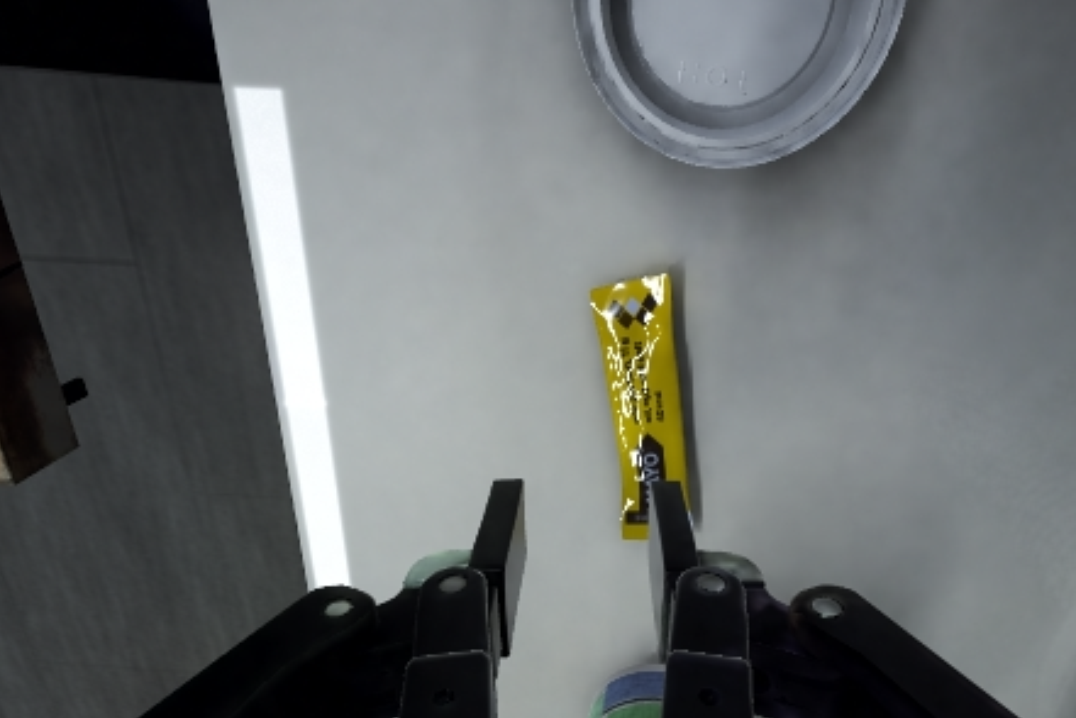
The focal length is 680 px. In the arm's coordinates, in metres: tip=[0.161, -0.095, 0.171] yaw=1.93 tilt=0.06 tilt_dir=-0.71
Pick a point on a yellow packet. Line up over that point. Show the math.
Yellow packet: pixel (642, 326)
Spot straight below the gripper: (607, 369)
Offset right in the picture ≈ 0.013 m
Offset up in the picture ≈ 0.018 m
Picture right, in the arm's axes = (cos(yaw), sin(yaw)) = (cos(1.93), sin(1.93)) = (-0.352, 0.936)
Picture up, in the arm's axes = (-sin(yaw), cos(yaw)) = (-0.936, -0.352)
Move = offset right × picture right + offset up × picture up = 0.013 × (-0.352, 0.936) + 0.018 × (-0.936, -0.352) = (-0.021, 0.006) m
Goal = tip + move = (0.161, -0.095) + (-0.021, 0.006) = (0.140, -0.089) m
Distance to move = √((-0.021)² + 0.006²) = 0.022 m
Lined up before the move (within 0.02 m)? 0.022 ≥ 0.02, so no
